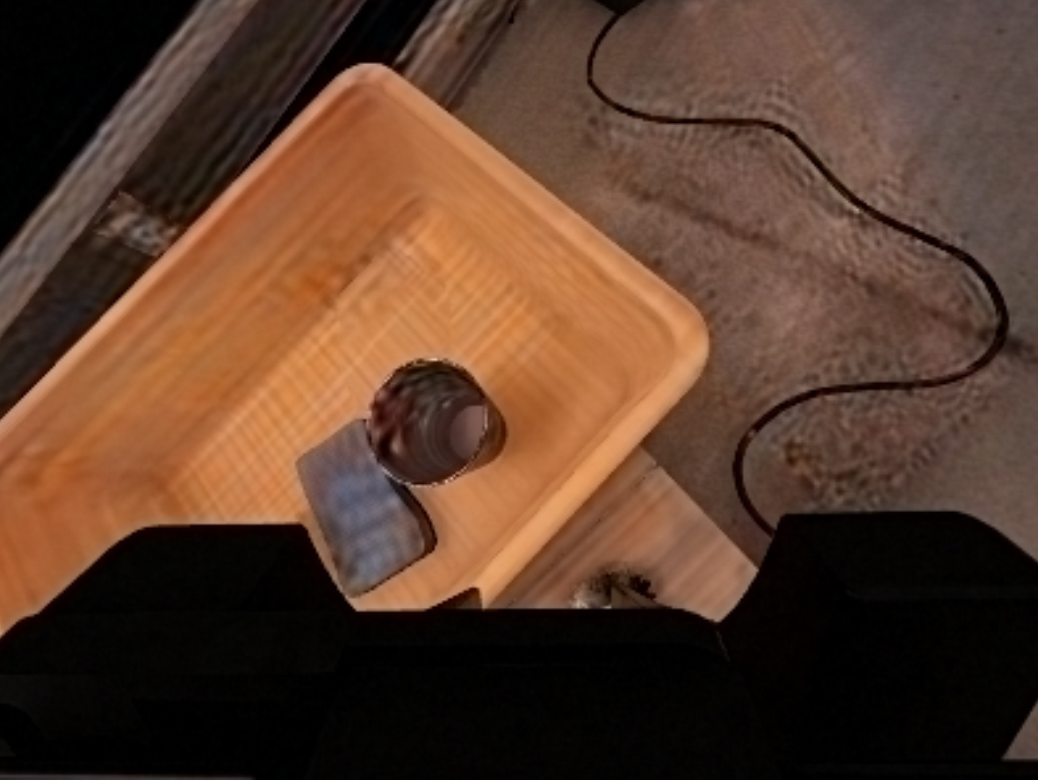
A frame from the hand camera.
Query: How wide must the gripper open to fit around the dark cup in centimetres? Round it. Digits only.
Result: 8
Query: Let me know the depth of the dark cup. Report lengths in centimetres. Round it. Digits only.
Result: 36
